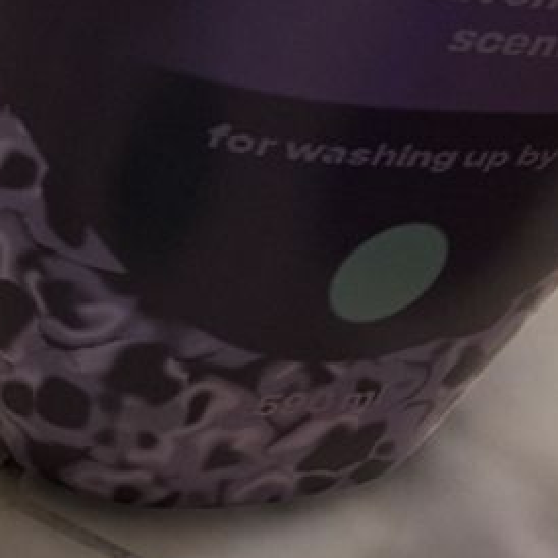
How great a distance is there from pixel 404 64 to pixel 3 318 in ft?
0.185

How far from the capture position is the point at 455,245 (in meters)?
0.229

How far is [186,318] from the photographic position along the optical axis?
21.9cm

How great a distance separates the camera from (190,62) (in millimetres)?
195

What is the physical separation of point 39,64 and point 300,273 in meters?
0.042

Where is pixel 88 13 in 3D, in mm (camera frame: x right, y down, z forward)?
(-20, -27, 192)

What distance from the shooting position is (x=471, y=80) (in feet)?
0.685

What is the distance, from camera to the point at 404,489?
0.866ft

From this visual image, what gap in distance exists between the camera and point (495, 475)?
274 mm

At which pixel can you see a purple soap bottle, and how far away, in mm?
(389, 43), 200 mm

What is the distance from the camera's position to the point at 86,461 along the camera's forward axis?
23.5cm

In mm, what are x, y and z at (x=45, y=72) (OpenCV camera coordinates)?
(-24, -22, 197)

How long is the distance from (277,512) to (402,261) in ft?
0.144

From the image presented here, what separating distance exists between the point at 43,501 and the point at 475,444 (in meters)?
0.071

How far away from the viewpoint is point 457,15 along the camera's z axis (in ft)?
0.658
